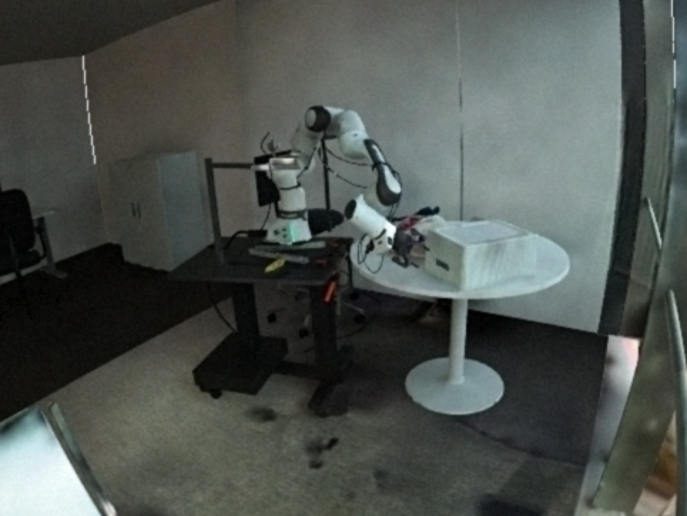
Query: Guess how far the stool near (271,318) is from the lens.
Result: The camera is 3.13 m from the stool near (271,318).
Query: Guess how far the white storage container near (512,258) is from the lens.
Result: The camera is 1.72 m from the white storage container near (512,258).
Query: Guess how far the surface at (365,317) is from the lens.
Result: The camera is 3.18 m from the surface at (365,317).
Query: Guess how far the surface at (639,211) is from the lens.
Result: The camera is 2.39 m from the surface at (639,211).
